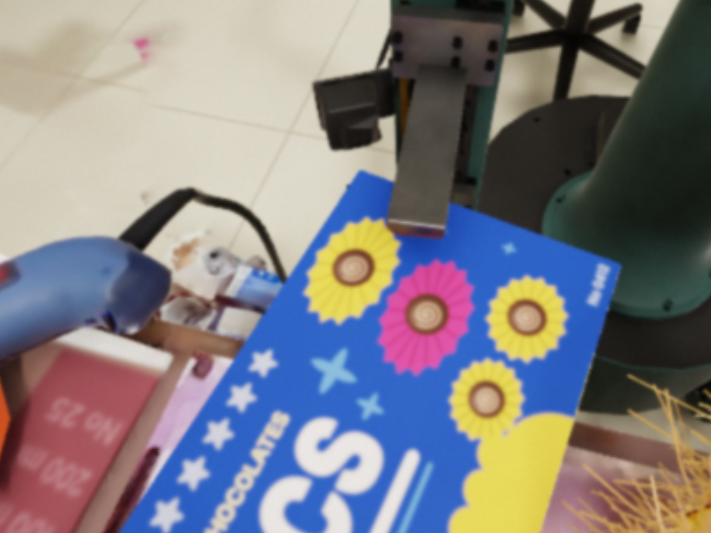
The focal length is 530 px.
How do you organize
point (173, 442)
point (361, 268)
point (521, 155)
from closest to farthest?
point (361, 268) → point (173, 442) → point (521, 155)

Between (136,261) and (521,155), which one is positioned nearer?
(136,261)

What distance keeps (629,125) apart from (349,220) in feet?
1.587

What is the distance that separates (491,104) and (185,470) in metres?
0.172

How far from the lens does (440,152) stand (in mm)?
169

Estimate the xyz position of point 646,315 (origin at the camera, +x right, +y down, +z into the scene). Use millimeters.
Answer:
(380, 64, 665)

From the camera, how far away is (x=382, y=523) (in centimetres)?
13.4

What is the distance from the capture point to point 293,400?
0.499 ft

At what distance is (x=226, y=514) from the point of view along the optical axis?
13.9 cm

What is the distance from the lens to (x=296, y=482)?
0.463 feet

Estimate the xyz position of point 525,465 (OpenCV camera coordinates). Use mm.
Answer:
(45, 52, 137)

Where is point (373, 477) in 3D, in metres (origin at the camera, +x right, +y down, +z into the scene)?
(0.005, 0.054, 0.140)

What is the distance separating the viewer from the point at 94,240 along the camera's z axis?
201 mm

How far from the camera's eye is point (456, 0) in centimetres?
17.6

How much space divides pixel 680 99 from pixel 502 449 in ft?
1.502

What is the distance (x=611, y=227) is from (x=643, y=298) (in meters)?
0.115

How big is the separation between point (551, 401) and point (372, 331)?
5.4cm

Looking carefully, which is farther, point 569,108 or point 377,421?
point 569,108

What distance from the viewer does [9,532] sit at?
0.601ft

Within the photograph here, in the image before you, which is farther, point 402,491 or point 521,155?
point 521,155

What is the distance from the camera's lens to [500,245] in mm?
170

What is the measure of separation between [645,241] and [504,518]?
0.567 meters

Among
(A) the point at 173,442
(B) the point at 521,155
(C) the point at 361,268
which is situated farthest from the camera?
(B) the point at 521,155
